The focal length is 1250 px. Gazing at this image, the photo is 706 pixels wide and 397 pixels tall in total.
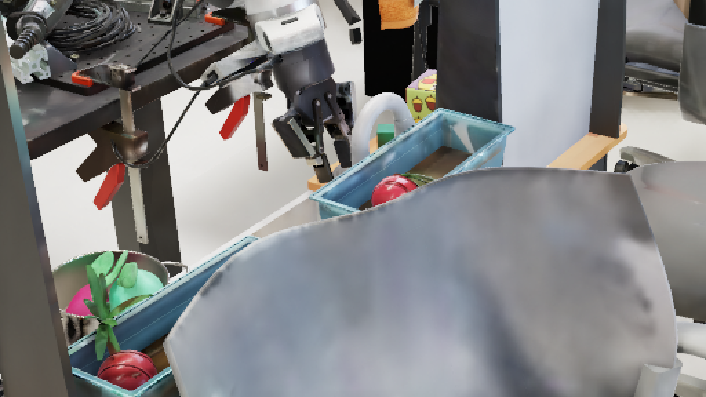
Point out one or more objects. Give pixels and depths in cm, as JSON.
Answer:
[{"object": "red toy", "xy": [123, 371], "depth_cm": 104.0}, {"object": "gray faucet spout", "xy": [399, 110], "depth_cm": 142.0}]

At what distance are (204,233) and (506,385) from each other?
1611mm

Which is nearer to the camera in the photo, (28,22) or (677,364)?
(677,364)

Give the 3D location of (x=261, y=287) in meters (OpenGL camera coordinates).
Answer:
(-0.080, -0.077, -1.087)

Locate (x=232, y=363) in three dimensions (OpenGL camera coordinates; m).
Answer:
(-0.100, -0.136, -1.038)

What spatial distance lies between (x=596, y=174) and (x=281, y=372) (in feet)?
1.175

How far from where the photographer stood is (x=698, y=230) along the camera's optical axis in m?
1.741

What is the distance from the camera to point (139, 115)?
180.9 cm

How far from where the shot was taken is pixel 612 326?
47.52 inches

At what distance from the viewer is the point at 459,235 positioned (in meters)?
1.194

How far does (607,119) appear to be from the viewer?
1779mm

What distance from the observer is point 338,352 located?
3.724 ft

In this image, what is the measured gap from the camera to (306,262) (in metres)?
1.116

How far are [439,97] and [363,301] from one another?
434 mm

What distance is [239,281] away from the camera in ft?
3.505

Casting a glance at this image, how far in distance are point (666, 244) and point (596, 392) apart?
533 millimetres

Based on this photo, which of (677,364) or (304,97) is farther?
(304,97)

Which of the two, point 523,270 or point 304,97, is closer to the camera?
point 523,270
